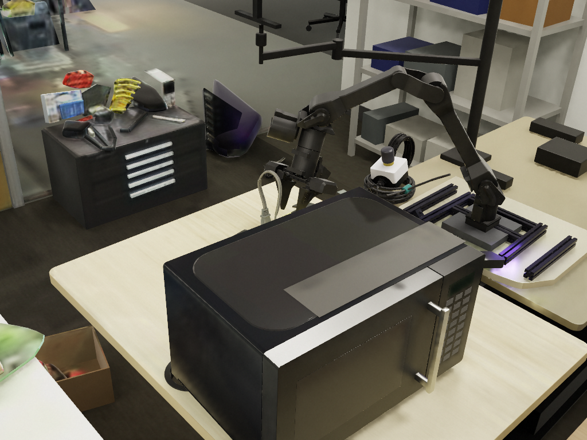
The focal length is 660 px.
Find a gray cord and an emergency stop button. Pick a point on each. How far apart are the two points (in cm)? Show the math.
Gray cord: at (258, 183), depth: about 150.0 cm
Emergency stop button: at (390, 168), depth: about 175.6 cm
Gap across the image: about 34.0 cm
Depth gap = 175.6 - 150.0 = 25.6 cm
Total distance = sqrt(gap across the image^2 + depth gap^2) = sqrt(34.0^2 + 25.6^2) = 42.6 cm
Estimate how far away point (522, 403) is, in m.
1.156
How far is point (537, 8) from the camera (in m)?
2.704
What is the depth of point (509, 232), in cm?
160.1
